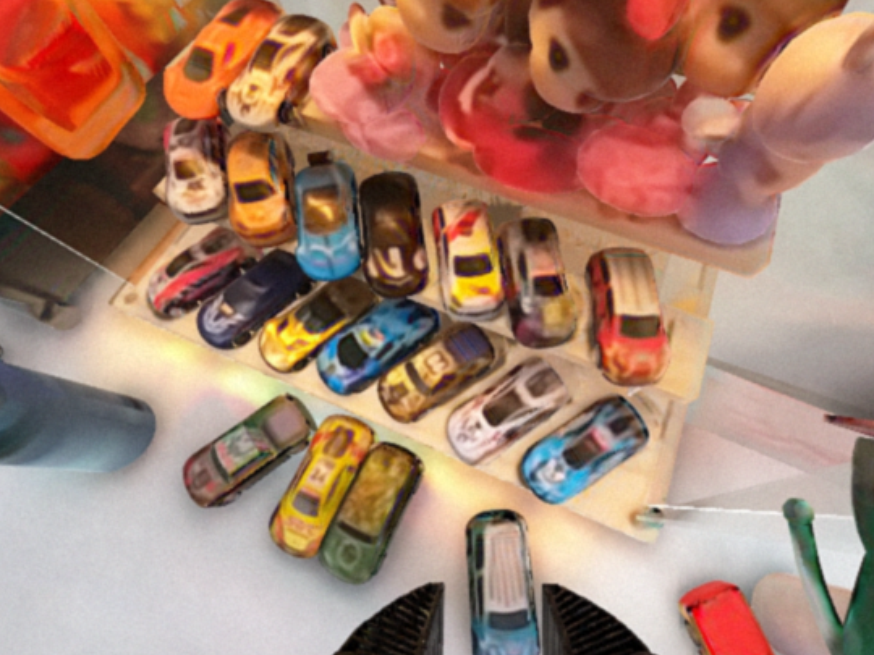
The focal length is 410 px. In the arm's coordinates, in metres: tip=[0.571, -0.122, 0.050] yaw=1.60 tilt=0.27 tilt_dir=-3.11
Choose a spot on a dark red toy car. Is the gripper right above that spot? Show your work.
Dark red toy car: at (235, 471)
Going straight down, the gripper lands at: (492, 605)
Offset right in the image ≈ -0.124 m
Offset up in the image ≈ 0.054 m
Image right, in the arm's axes = (cos(yaw), sin(yaw)) = (cos(1.60), sin(1.60)) = (-0.029, 1.000)
Image up, in the arm's axes = (-sin(yaw), cos(yaw)) = (-1.000, -0.029)
Move = offset right · image right + offset up · image up = -0.124 · (-0.029, 1.000) + 0.054 · (-1.000, -0.029) = (-0.050, -0.126) m
Target = tip + move = (0.571, -0.122) + (-0.050, -0.126) = (0.521, -0.248) m
Length of the move = √((-0.050)² + (-0.126)²) = 0.136 m
Lined up (within 0.02 m)? 0.136 ≥ 0.02, so no
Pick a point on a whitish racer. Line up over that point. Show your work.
Whitish racer: at (497, 427)
Going straight down, the gripper lands at: (492, 605)
Offset right in the image ≈ 0.003 m
Offset up in the image ≈ 0.073 m
Image right, in the arm's axes = (cos(yaw), sin(yaw)) = (cos(1.60), sin(1.60)) = (-0.029, 1.000)
Image up, in the arm's axes = (-sin(yaw), cos(yaw)) = (-1.000, -0.029)
Move = offset right · image right + offset up · image up = 0.003 · (-0.029, 1.000) + 0.073 · (-1.000, -0.029) = (-0.073, 0.001) m
Target = tip + move = (0.571, -0.122) + (-0.073, 0.001) = (0.498, -0.121) m
Length of the move = √((-0.073)² + 0.001²) = 0.073 m
Lined up already (within 0.02 m)? 0.073 ≥ 0.02, so no
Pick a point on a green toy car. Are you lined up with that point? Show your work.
Green toy car: at (352, 544)
Going straight down, the gripper lands at: (492, 605)
Offset right in the image ≈ -0.065 m
Offset up in the image ≈ 0.022 m
Image right, in the arm's axes = (cos(yaw), sin(yaw)) = (cos(1.60), sin(1.60)) = (-0.029, 1.000)
Image up, in the arm's axes = (-sin(yaw), cos(yaw)) = (-1.000, -0.029)
Move = offset right · image right + offset up · image up = -0.065 · (-0.029, 1.000) + 0.022 · (-1.000, -0.029) = (-0.020, -0.066) m
Target = tip + move = (0.571, -0.122) + (-0.020, -0.066) = (0.551, -0.188) m
Length of the move = √((-0.020)² + (-0.066)²) = 0.069 m
Lined up (within 0.02 m)? 0.069 ≥ 0.02, so no
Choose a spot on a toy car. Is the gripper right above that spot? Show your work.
Toy car: at (539, 291)
Going straight down, the gripper lands at: (492, 605)
Offset right in the image ≈ 0.021 m
Offset up in the image ≈ 0.126 m
Image right, in the arm's axes = (cos(yaw), sin(yaw)) = (cos(1.60), sin(1.60)) = (-0.029, 1.000)
Image up, in the arm's axes = (-sin(yaw), cos(yaw)) = (-1.000, -0.029)
Move = offset right · image right + offset up · image up = 0.021 · (-0.029, 1.000) + 0.126 · (-1.000, -0.029) = (-0.127, 0.017) m
Target = tip + move = (0.571, -0.122) + (-0.127, 0.017) = (0.444, -0.105) m
Length of the move = √((-0.127)² + 0.017²) = 0.128 m
Lined up (within 0.02 m)? 0.128 ≥ 0.02, so no
